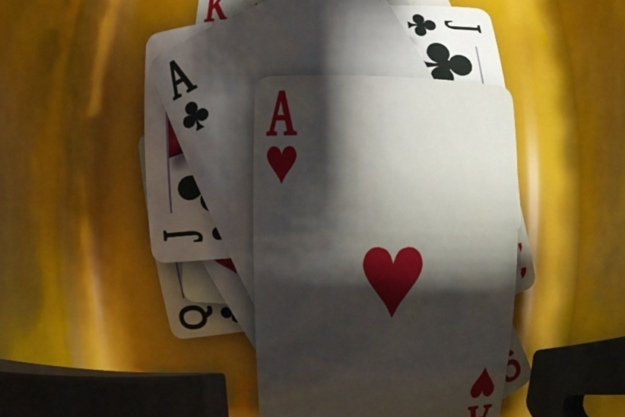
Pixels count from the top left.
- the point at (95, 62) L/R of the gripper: Left
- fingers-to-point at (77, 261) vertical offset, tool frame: 2.7 centimetres up
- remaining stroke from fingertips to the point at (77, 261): 2.0 centimetres
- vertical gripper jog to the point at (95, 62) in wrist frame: 8.6 centimetres up
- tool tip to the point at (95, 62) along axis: 2.0 centimetres
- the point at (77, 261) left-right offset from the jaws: 8.3 centimetres to the left
